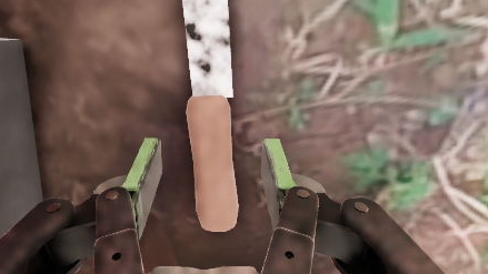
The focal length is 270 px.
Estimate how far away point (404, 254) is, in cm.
7.7
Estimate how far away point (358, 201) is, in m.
0.096
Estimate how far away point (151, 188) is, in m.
0.127
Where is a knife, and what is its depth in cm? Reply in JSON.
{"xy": [215, 81], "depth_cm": 15.4}
